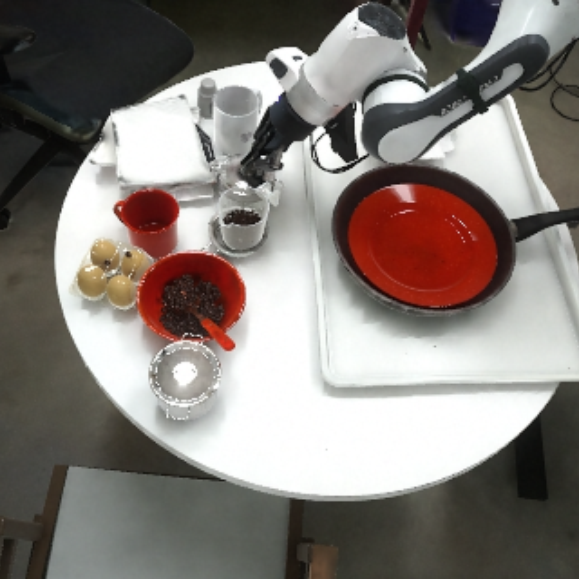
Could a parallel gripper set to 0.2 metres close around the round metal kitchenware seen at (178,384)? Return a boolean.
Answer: True
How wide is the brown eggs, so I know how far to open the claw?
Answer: It's about 0.092 metres across.
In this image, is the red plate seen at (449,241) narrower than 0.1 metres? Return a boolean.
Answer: False
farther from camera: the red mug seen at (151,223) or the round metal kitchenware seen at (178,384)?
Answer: The red mug is farther.
